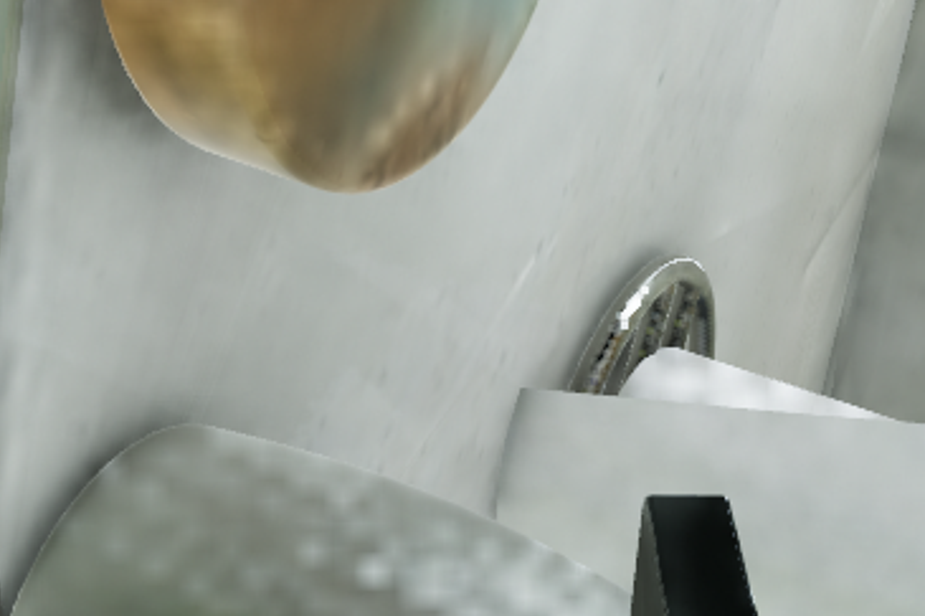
How far must you still advance to be level with the paper towel holder at (685,272)? Measure in inches. Number only.
14.3
Tool tip moves 6 in along its heading. Still short of the point at (617,107) afterwards? Return a boolean.
True
Determine whether the point at (622,513) is within 28 in of the end-effector fingertips. Return a boolean.
True
